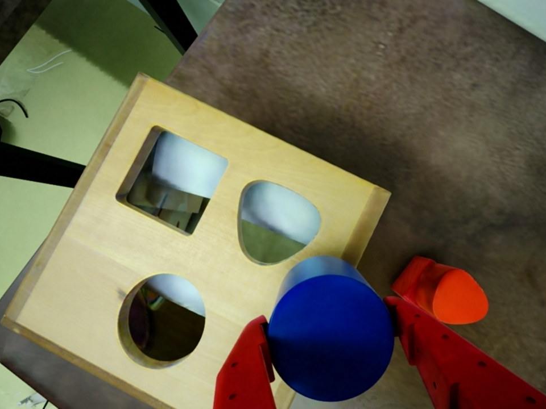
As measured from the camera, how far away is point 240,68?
0.30 metres

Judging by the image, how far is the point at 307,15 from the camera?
0.29 metres

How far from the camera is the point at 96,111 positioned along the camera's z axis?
1.14 metres

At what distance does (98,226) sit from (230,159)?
0.229 ft

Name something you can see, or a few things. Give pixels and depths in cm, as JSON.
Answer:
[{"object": "orange rounded triangle block", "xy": [440, 287], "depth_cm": 19.0}, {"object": "blue cylinder", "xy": [320, 316], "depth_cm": 8.5}]

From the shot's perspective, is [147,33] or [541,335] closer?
[541,335]

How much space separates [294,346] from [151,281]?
0.378 ft

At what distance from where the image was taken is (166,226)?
149 millimetres

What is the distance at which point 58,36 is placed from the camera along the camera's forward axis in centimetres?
118.6

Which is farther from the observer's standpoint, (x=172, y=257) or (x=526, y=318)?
(x=526, y=318)

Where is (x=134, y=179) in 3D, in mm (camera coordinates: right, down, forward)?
(-69, -13, 161)

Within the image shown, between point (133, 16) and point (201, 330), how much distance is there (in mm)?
1292

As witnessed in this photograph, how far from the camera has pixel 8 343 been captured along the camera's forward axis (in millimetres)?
307

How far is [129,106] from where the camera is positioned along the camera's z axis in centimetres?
15.6

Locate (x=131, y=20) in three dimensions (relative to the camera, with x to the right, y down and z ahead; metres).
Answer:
(-0.502, -0.664, 1.155)

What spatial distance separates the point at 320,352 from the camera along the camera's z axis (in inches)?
3.34

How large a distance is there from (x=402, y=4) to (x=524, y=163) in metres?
0.19

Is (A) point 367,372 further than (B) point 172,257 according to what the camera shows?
No
